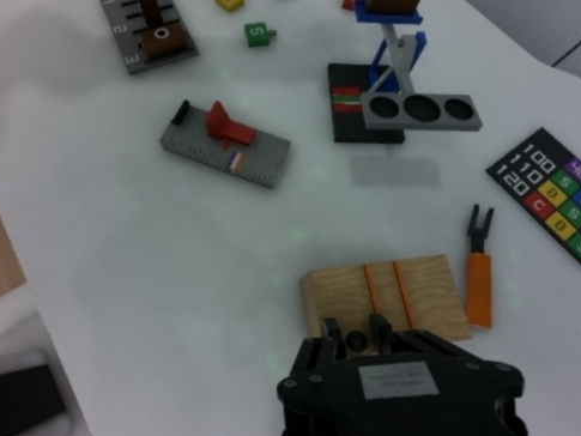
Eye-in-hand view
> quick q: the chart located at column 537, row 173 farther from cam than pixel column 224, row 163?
Yes
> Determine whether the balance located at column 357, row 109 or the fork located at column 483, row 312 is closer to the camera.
The fork
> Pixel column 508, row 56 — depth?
Approximately 37.1 centimeters
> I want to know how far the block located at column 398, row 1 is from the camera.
Approximately 27.5 centimeters
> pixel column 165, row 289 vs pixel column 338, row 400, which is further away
Pixel column 165, row 289
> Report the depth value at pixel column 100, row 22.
Approximately 32.1 centimeters
